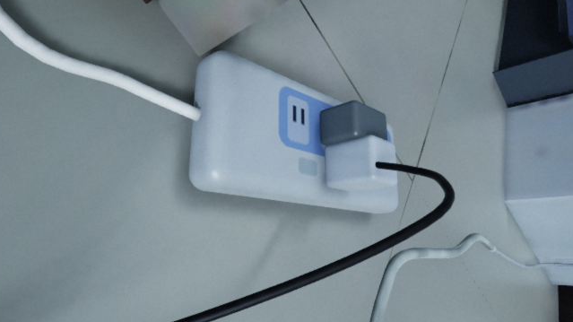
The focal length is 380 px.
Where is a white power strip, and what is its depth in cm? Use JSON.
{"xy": [284, 135], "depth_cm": 23.6}
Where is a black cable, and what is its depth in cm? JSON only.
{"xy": [448, 195], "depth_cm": 16.2}
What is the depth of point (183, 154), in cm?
21.8
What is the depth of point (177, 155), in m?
0.215
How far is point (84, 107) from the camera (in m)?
0.185
